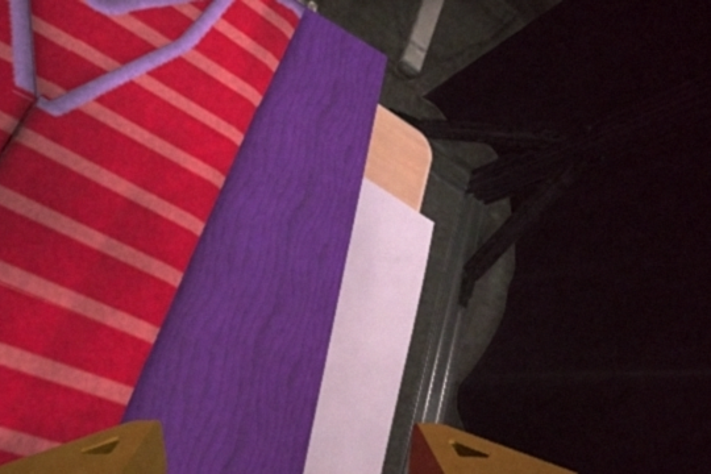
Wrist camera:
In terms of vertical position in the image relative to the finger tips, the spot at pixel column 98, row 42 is further up.
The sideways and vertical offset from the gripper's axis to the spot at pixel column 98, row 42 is 9.2 centimetres to the left and 5.9 centimetres up.
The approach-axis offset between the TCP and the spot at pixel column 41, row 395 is 7.0 centimetres.
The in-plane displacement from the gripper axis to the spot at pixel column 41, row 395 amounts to 9.2 centimetres to the left and 5.6 centimetres down.
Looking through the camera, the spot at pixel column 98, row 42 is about 22.7 centimetres away.
